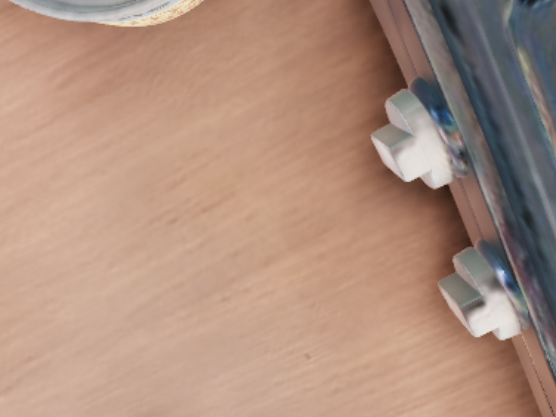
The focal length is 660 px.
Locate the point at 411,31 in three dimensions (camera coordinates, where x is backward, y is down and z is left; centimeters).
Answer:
(-15.7, -4.1, -3.1)

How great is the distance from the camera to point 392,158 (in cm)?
16.4

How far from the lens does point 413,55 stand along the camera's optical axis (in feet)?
0.542

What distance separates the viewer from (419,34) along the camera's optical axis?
0.153 meters

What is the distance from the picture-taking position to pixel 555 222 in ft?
0.516

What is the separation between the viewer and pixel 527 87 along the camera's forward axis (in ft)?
0.489

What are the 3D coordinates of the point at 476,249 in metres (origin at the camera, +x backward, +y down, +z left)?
(-0.186, 0.012, -0.055)

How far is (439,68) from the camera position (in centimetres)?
15.5

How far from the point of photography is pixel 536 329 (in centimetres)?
17.3

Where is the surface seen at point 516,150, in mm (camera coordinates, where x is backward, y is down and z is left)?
(-154, -13, -54)

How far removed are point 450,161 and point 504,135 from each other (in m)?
0.015

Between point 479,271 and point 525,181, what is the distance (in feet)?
0.098

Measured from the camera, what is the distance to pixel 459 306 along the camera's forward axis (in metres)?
0.174

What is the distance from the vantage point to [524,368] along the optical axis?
0.687ft
